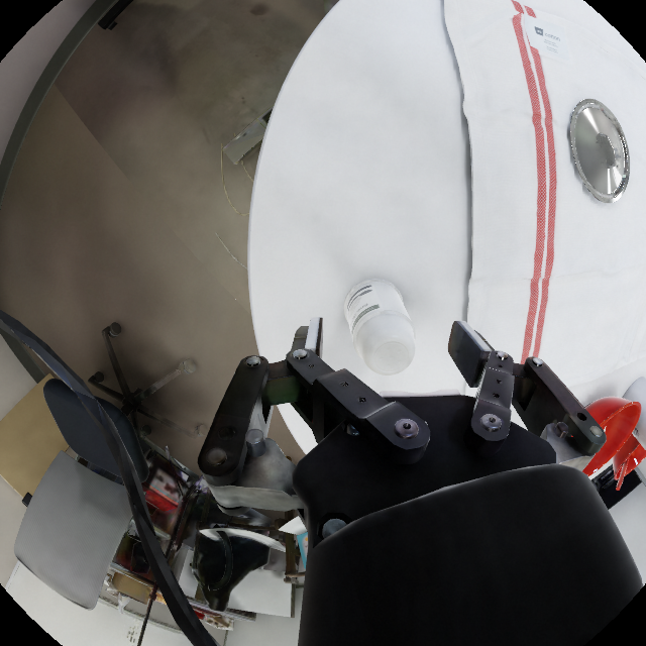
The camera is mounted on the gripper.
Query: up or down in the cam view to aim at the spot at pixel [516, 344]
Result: down
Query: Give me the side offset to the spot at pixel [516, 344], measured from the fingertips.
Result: right: 13.9 cm
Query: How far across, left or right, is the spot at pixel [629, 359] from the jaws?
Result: right: 37.6 cm
